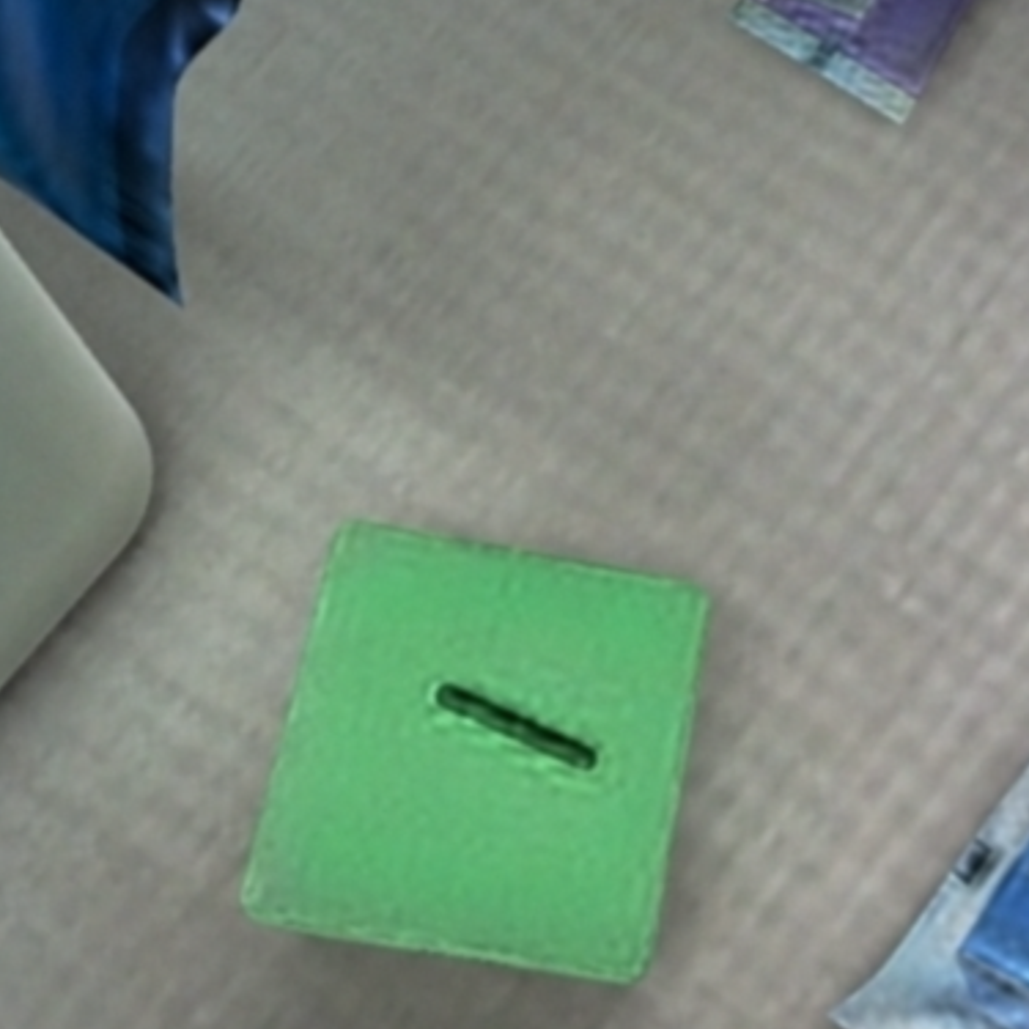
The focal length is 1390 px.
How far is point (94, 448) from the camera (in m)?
0.29
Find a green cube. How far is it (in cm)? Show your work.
Location: (476, 731)
Opposite edges: (441, 954), (516, 549)
Apparent size = √((516 − 441)² + (954 − 549)²) = 412 px
Physical size ≈ 7.4 cm
Distance = focal length × physical size ÷ apparent size = 1390 × 7.4 ÷ 412 = 25.0 cm
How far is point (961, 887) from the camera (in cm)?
29.5
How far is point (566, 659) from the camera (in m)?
0.25
